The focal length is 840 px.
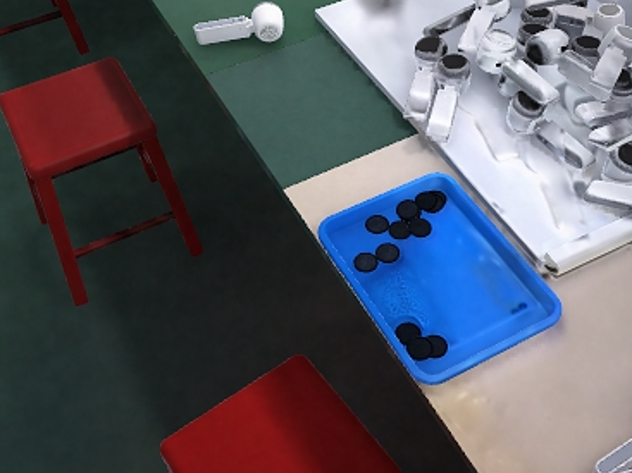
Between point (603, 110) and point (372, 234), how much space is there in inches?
16.90

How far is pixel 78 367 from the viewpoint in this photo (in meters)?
2.088

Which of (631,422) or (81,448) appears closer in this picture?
(631,422)

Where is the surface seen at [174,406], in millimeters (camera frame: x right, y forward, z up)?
(-328, 2002, -397)

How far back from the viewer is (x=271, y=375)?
149.9cm

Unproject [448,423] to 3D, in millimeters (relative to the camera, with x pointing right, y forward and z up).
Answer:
(173, 1099, -244)

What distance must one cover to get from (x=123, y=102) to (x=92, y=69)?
156 mm

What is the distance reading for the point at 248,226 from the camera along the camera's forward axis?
2.342 meters

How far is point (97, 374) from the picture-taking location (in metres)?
2.072

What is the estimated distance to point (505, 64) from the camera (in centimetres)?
138.1

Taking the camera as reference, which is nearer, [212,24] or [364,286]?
[364,286]

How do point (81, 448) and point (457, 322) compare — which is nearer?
point (457, 322)

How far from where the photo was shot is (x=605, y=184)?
1290 millimetres

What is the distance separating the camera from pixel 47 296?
7.314 feet

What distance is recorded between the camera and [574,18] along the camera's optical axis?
1.546 metres

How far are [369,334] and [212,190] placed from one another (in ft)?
2.183

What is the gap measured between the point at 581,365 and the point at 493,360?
0.390 ft
